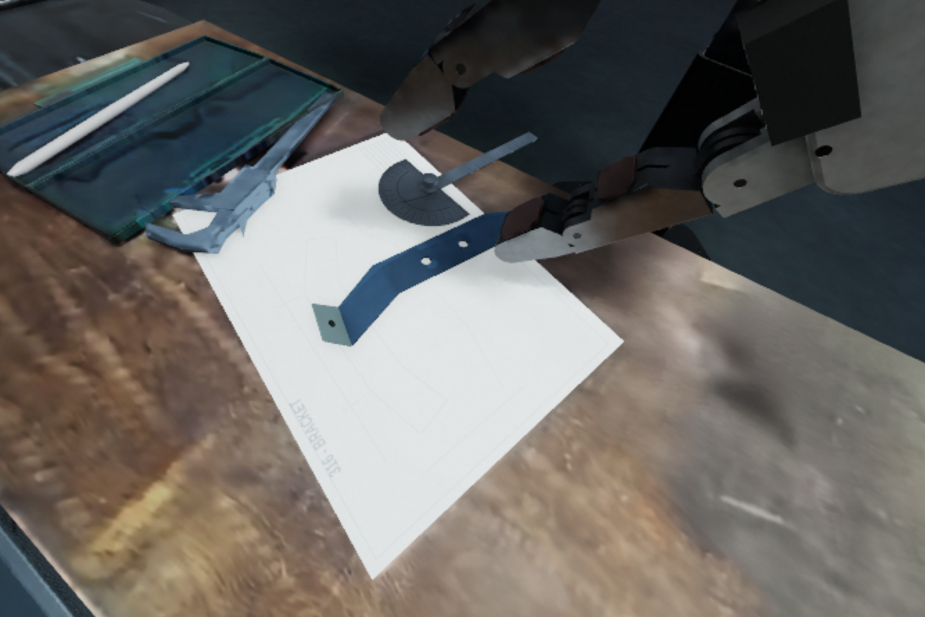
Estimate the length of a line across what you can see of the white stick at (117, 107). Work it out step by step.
True size ~ 19.7 cm
Edge pixels: (11, 174), (188, 63)
Size in pixels = sqrt((188 - 11)**2 + (174 - 63)**2) = 209 px
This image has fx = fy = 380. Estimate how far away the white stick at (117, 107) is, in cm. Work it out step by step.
Depth = focal length * true size / size in pixels = 380 * 19.7 / 209 = 35.8 cm
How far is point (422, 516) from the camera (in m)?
0.205
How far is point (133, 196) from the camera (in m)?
0.313
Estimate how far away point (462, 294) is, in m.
0.289
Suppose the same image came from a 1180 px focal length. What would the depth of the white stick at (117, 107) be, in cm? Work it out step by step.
Depth = focal length * true size / size in pixels = 1180 * 19.7 / 209 = 111.2 cm
